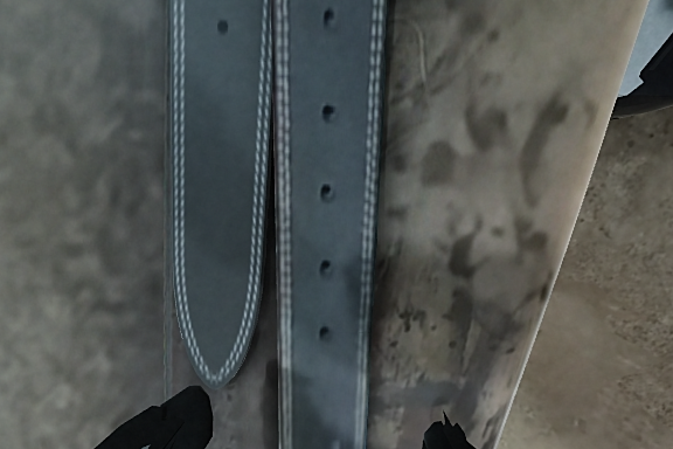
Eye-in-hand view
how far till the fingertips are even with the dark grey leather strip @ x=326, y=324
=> 1.6 cm
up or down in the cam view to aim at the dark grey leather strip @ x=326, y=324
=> Up
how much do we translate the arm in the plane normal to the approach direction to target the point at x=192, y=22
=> Left by 3.9 cm / up by 12.8 cm
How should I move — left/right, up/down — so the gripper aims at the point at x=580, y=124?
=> Right by 8.5 cm / up by 9.8 cm
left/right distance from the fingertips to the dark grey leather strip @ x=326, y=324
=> Right by 0.4 cm
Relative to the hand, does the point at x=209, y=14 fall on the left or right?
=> Left
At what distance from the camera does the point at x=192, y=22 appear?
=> 8.1 cm
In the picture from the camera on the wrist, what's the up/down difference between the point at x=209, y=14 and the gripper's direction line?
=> Up by 13.0 cm
